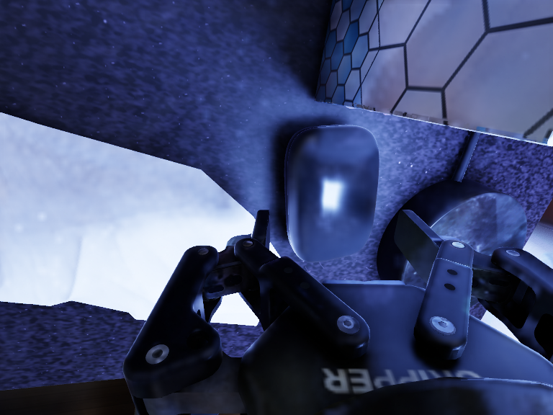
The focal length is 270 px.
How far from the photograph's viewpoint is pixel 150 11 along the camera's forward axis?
13.1 cm

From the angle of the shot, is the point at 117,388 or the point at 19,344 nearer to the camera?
the point at 19,344

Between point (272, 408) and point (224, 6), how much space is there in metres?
0.168

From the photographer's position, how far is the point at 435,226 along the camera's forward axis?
0.628 feet

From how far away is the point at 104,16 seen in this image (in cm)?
12.7

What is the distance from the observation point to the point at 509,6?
61mm

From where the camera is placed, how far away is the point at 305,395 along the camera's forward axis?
0.062m

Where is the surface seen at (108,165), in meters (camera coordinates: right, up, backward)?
(-0.090, 0.023, -0.145)

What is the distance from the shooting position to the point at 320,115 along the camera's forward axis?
0.172m

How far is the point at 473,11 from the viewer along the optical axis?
6.9cm

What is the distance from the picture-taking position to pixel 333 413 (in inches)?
1.66

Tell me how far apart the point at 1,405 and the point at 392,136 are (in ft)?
5.027

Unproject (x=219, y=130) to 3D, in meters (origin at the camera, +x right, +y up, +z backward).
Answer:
(-0.034, 0.046, -0.160)

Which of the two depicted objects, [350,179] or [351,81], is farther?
[350,179]

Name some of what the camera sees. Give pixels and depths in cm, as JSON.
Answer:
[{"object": "black computer mouse", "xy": [330, 186], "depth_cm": 15.6}]

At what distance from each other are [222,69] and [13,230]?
0.141 meters

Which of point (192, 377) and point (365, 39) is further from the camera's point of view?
point (365, 39)

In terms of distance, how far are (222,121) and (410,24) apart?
0.339ft
